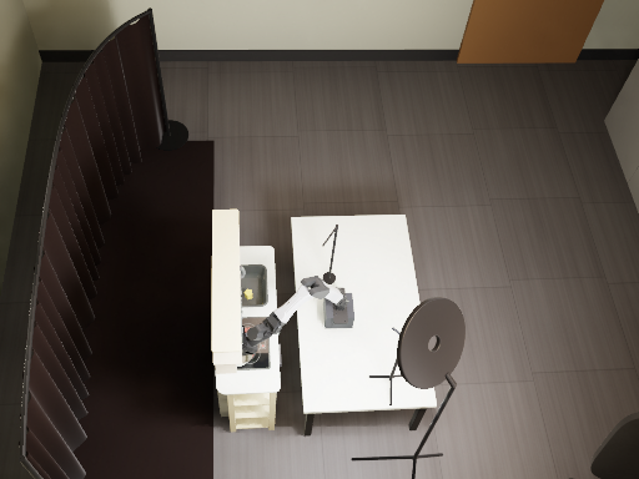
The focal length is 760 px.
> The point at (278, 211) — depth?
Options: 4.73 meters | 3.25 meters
4.73 meters
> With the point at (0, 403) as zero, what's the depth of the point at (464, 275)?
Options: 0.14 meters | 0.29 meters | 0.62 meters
0.62 meters
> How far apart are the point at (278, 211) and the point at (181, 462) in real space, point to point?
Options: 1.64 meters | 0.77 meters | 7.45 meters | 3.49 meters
1.64 meters
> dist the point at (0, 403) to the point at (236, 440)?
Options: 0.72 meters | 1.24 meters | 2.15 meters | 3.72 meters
1.24 meters
